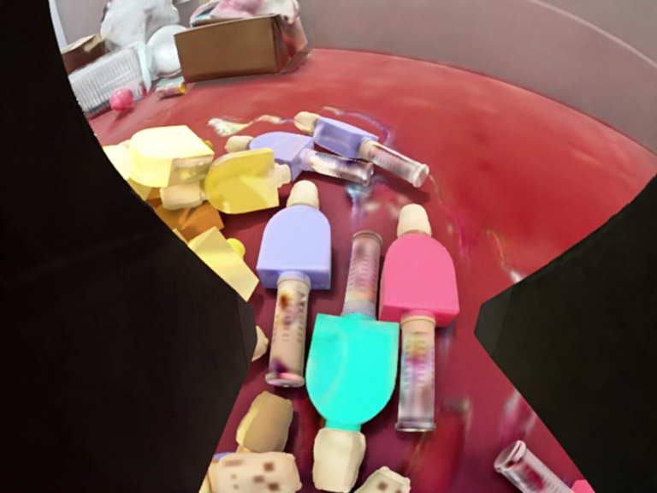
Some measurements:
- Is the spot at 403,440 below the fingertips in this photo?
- Yes.
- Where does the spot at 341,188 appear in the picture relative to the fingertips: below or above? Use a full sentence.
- The spot at 341,188 appears above the fingertips in the picture.
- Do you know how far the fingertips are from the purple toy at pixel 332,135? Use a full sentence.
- The gap from the gripper tips to the purple toy at pixel 332,135 is around 9.3 inches.
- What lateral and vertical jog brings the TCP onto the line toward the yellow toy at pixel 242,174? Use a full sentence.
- The lateral and vertical move bringing the gripper in line with the yellow toy at pixel 242,174 is 3.3 inches left and 1.3 inches up.
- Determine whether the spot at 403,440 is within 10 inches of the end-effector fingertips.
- Yes
